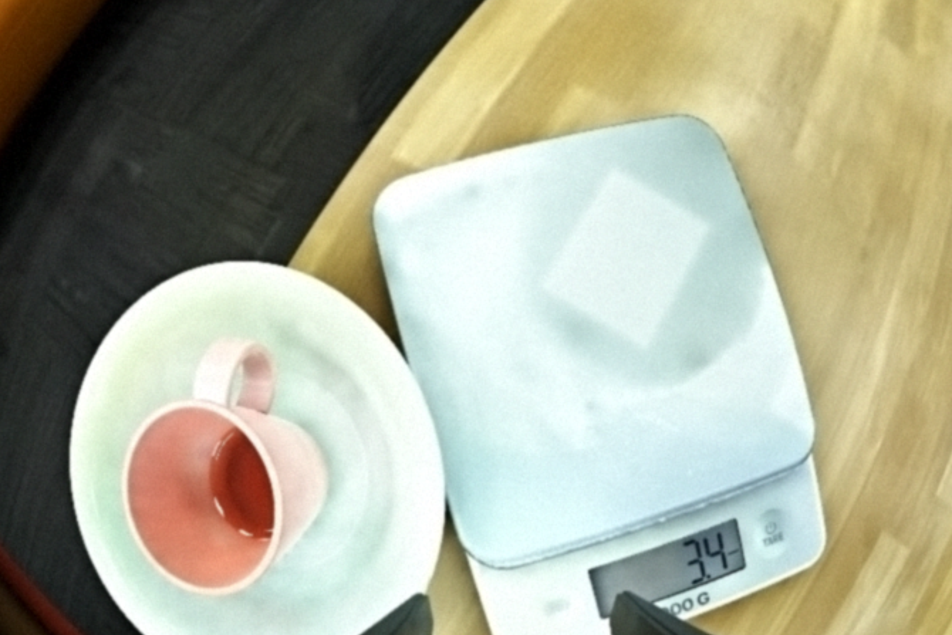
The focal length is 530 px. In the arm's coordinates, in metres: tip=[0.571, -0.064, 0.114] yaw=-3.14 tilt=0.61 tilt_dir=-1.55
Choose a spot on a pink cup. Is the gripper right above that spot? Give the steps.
Pink cup: at (189, 485)
Where the gripper would land: (514, 525)
Offset right in the picture ≈ -0.125 m
Offset up in the picture ≈ 0.011 m
Picture right, in the arm's axes = (cos(yaw), sin(yaw)) = (cos(-3.14), sin(-3.14)) = (-1.000, -0.002)
Picture up, in the arm's axes = (-sin(yaw), cos(yaw)) = (0.002, -1.000)
Move = offset right × picture right + offset up × picture up = -0.125 × (-1.000, -0.002) + 0.011 × (0.002, -1.000) = (0.125, -0.011) m
New position = tip + move = (0.571, -0.064) + (0.125, -0.011) = (0.696, -0.075) m
Distance to move = √(0.125² + (-0.011)²) = 0.125 m
Lined up (within 0.02 m)? 0.125 ≥ 0.02, so no
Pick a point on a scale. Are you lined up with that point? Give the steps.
Scale: at (645, 368)
Where the gripper would land: (514, 525)
Offset right in the picture ≈ 0.047 m
Offset up in the picture ≈ 0.057 m
Picture right, in the arm's axes = (cos(yaw), sin(yaw)) = (cos(-3.14), sin(-3.14)) = (-1.000, -0.002)
Picture up, in the arm's axes = (-sin(yaw), cos(yaw)) = (0.002, -1.000)
Move = offset right × picture right + offset up × picture up = 0.047 × (-1.000, -0.002) + 0.057 × (0.002, -1.000) = (-0.047, -0.057) m
New position = tip + move = (0.571, -0.064) + (-0.047, -0.057) = (0.524, -0.121) m
Distance to move = √((-0.047)² + (-0.057)²) = 0.074 m
Lined up (within 0.02 m)? 0.074 ≥ 0.02, so no
